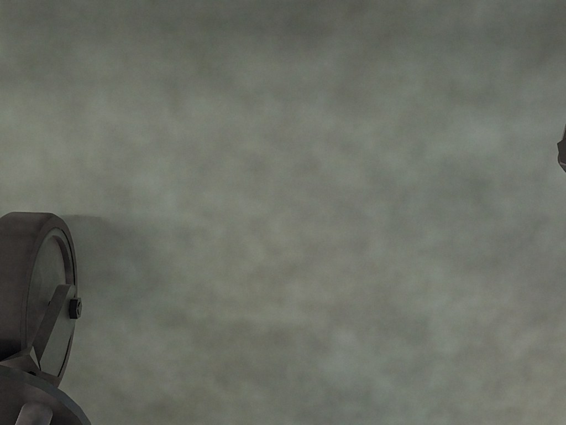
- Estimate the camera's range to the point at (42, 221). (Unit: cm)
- Looking through the camera, the point at (42, 221) is about 58.3 centimetres away.
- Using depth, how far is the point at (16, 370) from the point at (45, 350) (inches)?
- A straight line from the point at (16, 370) to the point at (45, 350) would be 4.8 inches long.
